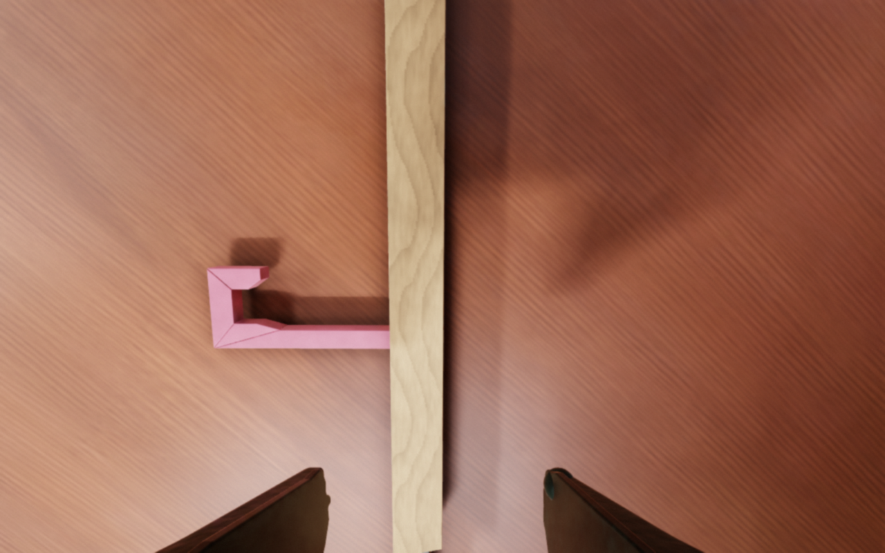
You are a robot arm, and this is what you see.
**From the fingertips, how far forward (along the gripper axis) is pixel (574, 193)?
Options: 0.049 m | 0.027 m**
0.049 m

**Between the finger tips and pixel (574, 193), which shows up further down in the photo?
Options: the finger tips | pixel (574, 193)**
the finger tips

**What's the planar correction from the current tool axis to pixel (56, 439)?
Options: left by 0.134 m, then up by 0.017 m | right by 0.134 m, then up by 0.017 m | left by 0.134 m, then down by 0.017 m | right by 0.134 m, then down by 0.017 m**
left by 0.134 m, then down by 0.017 m

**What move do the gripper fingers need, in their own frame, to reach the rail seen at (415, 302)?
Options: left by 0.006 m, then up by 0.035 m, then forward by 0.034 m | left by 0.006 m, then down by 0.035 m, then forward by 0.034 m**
left by 0.006 m, then up by 0.035 m, then forward by 0.034 m

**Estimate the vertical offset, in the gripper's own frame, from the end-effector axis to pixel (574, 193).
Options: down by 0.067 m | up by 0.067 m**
up by 0.067 m

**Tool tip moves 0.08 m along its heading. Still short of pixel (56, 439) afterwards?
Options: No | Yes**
No

